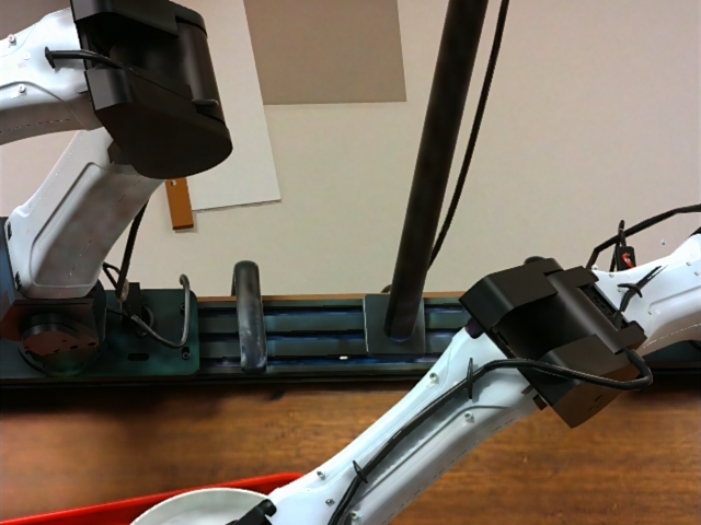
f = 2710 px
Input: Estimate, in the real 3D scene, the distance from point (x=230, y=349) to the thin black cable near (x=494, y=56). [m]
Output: My estimate is 0.41 m.
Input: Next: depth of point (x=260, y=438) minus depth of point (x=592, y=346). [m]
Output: By about 0.33 m.
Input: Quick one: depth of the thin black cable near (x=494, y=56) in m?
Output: Roughly 1.72 m from the viewpoint.
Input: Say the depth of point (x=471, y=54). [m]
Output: Somewhere near 1.66 m.
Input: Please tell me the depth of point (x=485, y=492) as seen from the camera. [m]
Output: It's about 2.01 m away.
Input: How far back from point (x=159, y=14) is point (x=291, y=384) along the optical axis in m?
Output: Roughly 0.37 m farther from the camera.
